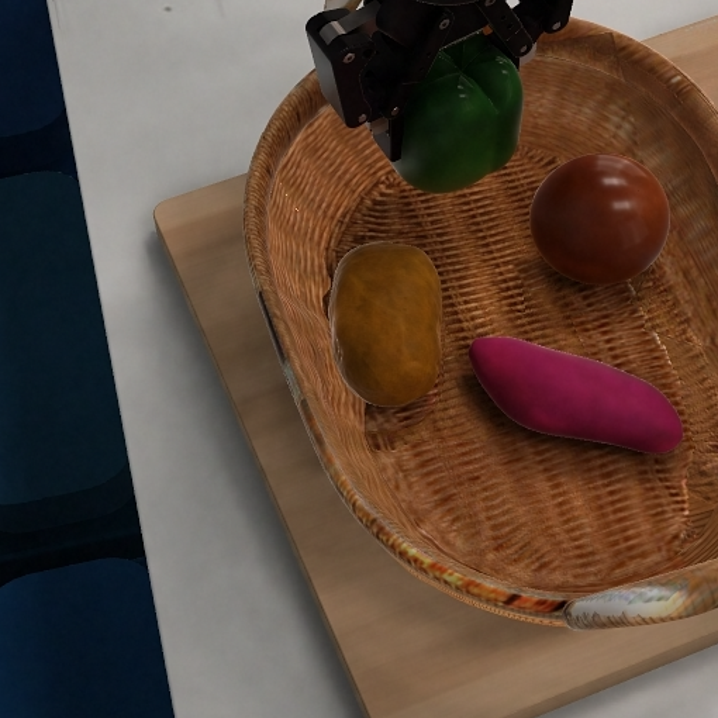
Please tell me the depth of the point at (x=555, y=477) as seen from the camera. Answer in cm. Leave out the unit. 93.8
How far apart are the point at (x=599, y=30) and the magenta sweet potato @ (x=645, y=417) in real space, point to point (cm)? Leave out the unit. 22.6
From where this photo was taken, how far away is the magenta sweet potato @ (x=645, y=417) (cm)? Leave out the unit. 92.2
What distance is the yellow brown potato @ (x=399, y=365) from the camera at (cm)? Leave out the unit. 92.7
